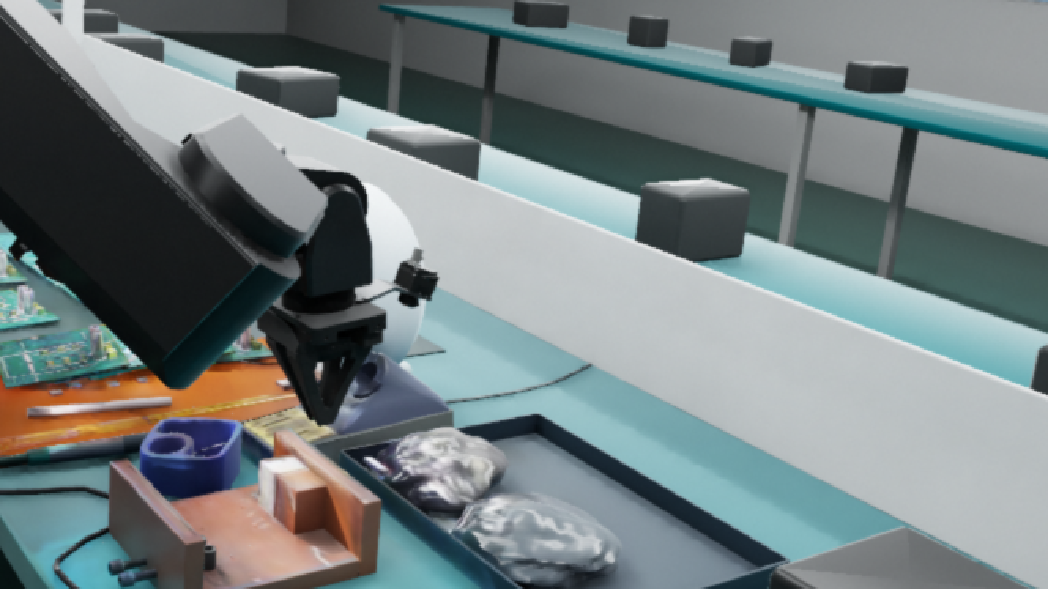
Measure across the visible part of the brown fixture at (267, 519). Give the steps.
Physical span ~ 20.2 cm
Endpoints: (121, 546), (379, 499)
Span in pixels = sqrt((379 - 121)**2 + (546 - 499)**2) = 262 px
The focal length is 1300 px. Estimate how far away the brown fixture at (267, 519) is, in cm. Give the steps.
Distance = focal length * physical span / span in pixels = 1300 * 20.2 / 262 = 100.2 cm
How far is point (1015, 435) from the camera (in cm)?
108.2
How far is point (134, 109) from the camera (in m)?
2.590
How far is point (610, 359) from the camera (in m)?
1.488
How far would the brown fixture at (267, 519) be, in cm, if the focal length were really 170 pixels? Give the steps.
Distance = focal length * physical span / span in pixels = 170 * 20.2 / 262 = 13.1 cm
